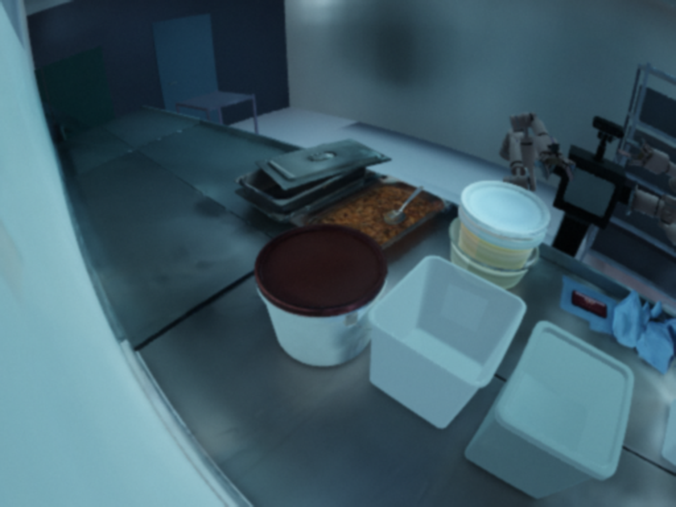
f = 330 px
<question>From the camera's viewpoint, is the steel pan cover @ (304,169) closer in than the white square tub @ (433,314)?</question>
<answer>no</answer>
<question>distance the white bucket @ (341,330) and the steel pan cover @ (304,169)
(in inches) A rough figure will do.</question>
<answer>The direct distance between the white bucket @ (341,330) and the steel pan cover @ (304,169) works out to 31 inches.</answer>
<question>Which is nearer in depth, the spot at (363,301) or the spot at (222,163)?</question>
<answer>Comparing the spot at (363,301) and the spot at (222,163), the smaller distance from the camera belongs to the spot at (363,301).</answer>
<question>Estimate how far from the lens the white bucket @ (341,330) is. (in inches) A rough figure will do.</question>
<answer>Along the camera's viewing axis, the white bucket @ (341,330) is 26 inches out.</answer>
